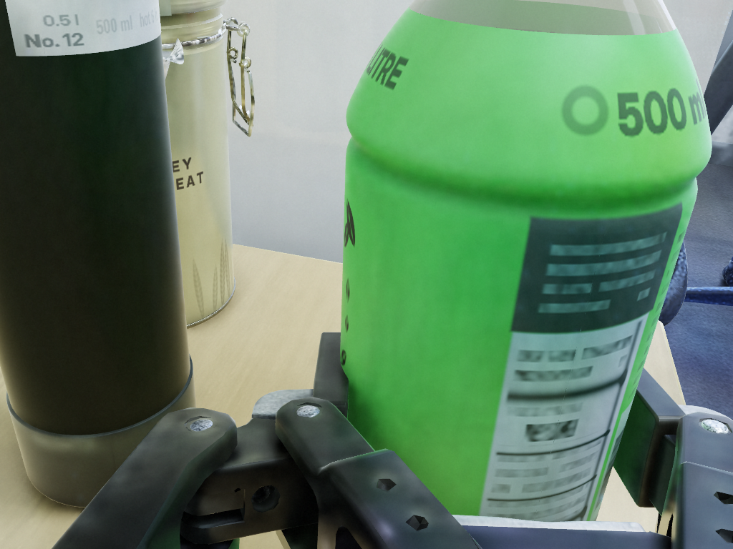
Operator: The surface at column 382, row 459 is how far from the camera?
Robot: 99 millimetres
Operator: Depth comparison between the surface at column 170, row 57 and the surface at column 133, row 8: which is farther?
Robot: the surface at column 170, row 57
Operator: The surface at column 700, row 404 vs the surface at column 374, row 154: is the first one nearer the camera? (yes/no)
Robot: no
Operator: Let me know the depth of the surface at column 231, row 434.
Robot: 113 millimetres
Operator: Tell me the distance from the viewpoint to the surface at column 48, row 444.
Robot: 220 millimetres
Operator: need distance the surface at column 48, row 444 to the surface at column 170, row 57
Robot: 149 millimetres
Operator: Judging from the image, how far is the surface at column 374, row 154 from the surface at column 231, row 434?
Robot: 54 millimetres
